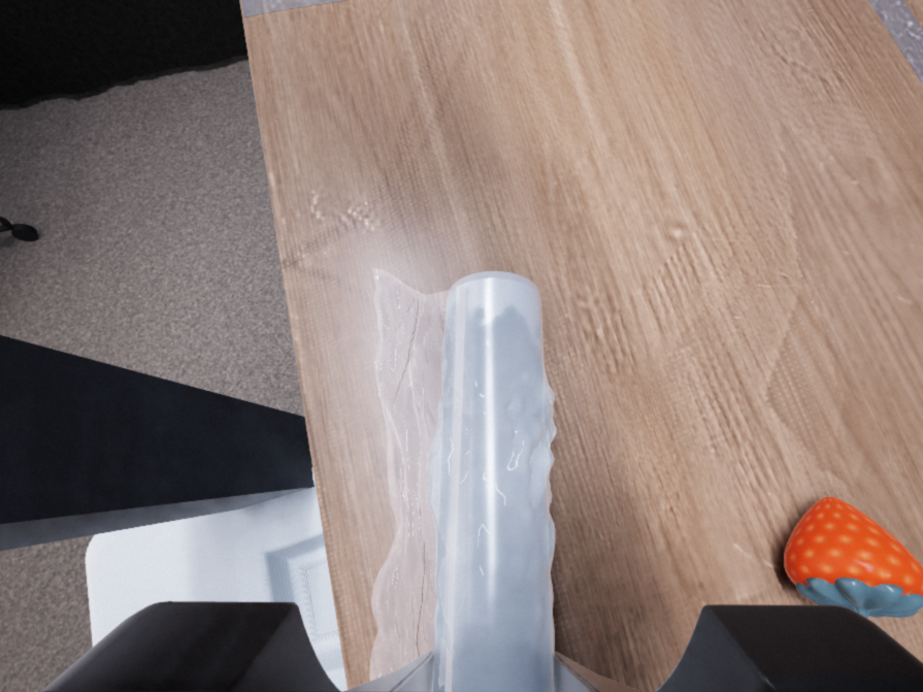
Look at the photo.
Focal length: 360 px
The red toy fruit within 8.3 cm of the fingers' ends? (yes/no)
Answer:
No
